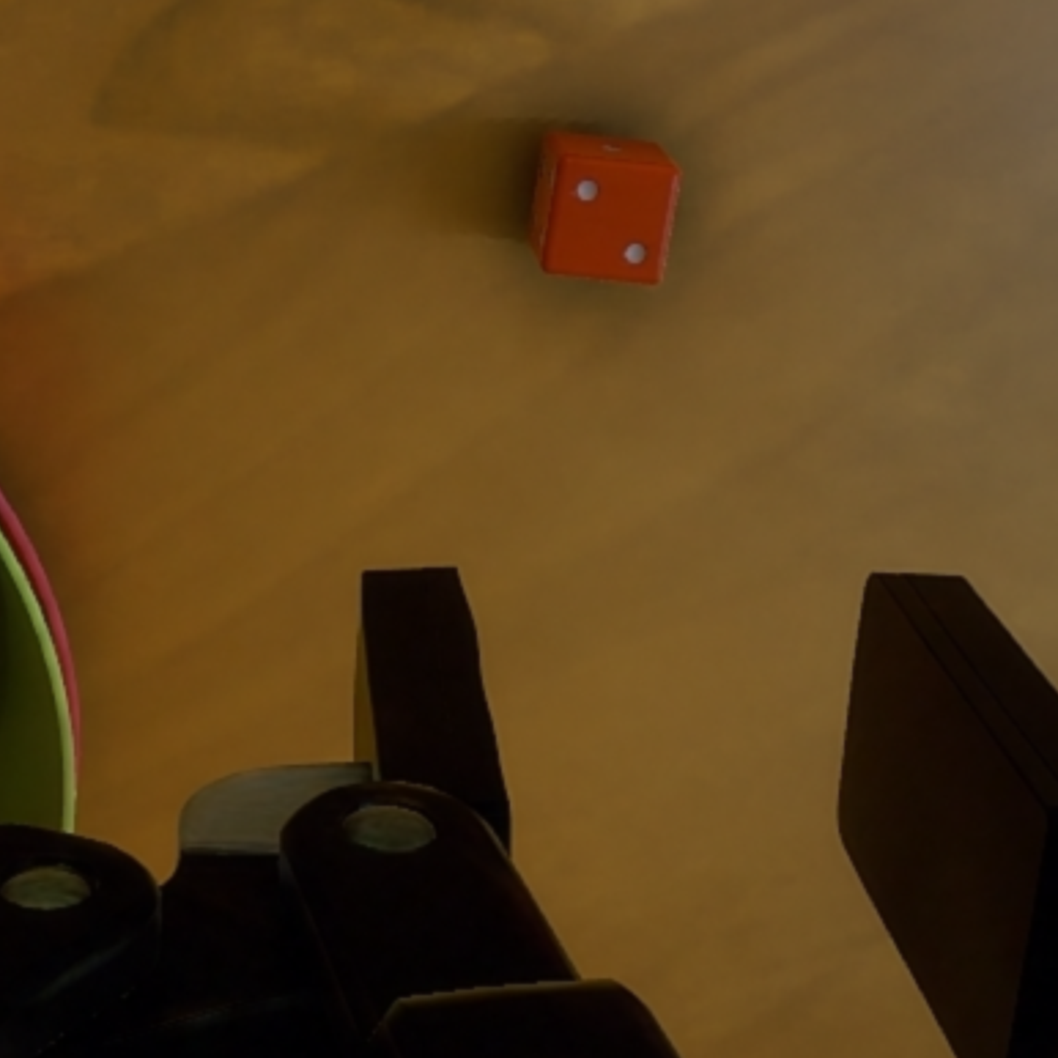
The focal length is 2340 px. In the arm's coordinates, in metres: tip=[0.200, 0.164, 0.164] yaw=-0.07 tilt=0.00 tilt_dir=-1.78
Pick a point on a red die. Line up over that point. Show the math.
Red die: at (607, 231)
Where the gripper would land: (456, 225)
Error right in the picture ≈ 0.017 m
Error up in the picture ≈ 0.003 m
Picture right, in the arm's axes = (cos(yaw), sin(yaw)) = (cos(-0.07), sin(-0.07)) = (0.998, -0.070)
Picture up, in the arm's axes = (-sin(yaw), cos(yaw)) = (0.070, 0.998)
Move = error right · picture right + error up · picture up = 0.017 · (0.998, -0.070) + 0.003 · (0.070, 0.998) = (0.017, 0.002) m
Goal = tip + move = (0.200, 0.164) + (0.017, 0.002) = (0.217, 0.166) m
Length of the move = √(0.017² + 0.002²) = 0.017 m
Already lined up (within 0.02 m)? 0.017 < 0.02, so yes
